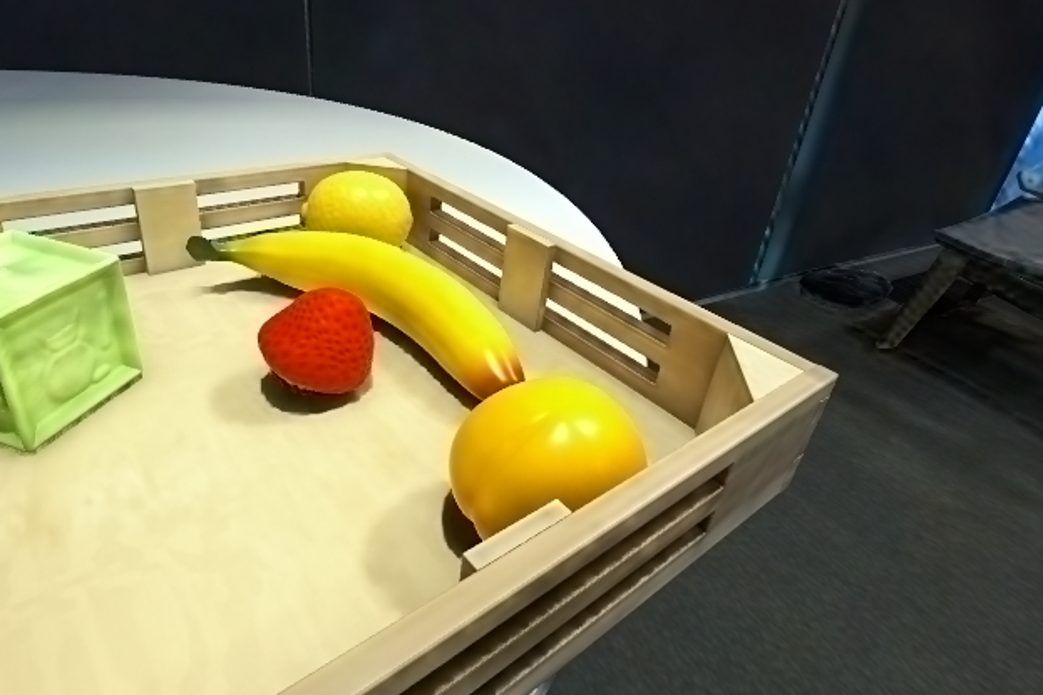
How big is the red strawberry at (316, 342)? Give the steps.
Actual span: about 4.3 cm
Opposite edges: (261, 352), (373, 333)
Apparent span = sqrt((373 - 261)^2 + (352 - 333)^2) = 114 px
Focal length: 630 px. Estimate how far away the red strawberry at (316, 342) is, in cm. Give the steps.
Distance from the camera = focal length * actual span / apparent span = 630 * 4.3 / 114 = 23.8 cm
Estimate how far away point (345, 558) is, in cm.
19.5
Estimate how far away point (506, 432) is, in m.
0.18
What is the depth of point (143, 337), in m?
0.29
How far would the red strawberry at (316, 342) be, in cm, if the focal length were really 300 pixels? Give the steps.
Distance from the camera = focal length * actual span / apparent span = 300 * 4.3 / 114 = 11.3 cm
